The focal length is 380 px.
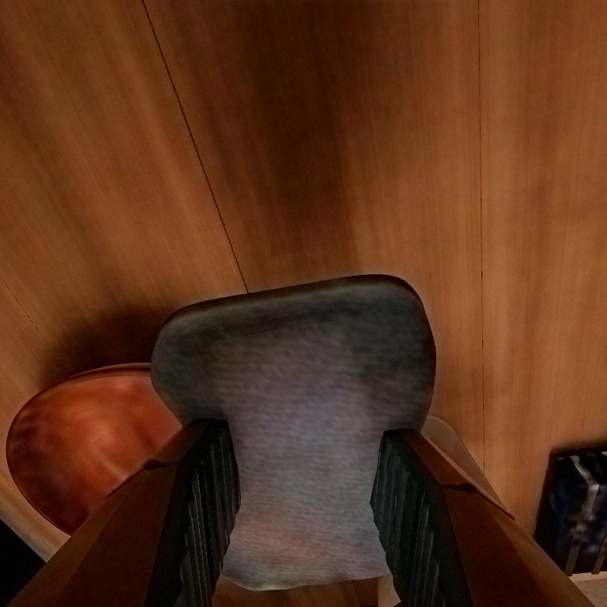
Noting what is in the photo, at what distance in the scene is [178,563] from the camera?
0.054 metres

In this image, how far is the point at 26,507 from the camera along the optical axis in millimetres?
356

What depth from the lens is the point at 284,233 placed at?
224 mm

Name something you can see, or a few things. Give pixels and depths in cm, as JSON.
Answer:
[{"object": "blue grey sponge", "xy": [374, 363], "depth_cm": 9.2}]

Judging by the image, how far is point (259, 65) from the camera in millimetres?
182

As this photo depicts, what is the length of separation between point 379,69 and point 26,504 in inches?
18.07

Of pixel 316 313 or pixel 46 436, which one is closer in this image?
pixel 316 313

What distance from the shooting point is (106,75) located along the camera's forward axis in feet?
0.605

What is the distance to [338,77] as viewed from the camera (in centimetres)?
18.4

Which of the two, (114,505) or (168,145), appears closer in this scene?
(114,505)

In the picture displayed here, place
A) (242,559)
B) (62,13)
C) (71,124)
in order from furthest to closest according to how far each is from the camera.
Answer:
1. (71,124)
2. (62,13)
3. (242,559)

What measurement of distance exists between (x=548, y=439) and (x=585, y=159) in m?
0.222

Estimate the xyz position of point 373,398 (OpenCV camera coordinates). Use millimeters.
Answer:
(18, 25, 98)

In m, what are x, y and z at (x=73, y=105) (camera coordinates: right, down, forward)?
(-0.117, -0.101, 0.191)

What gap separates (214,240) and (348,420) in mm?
157

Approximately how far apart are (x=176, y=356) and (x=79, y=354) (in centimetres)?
22.0

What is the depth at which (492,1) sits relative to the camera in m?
0.170

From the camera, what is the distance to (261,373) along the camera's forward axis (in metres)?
0.093
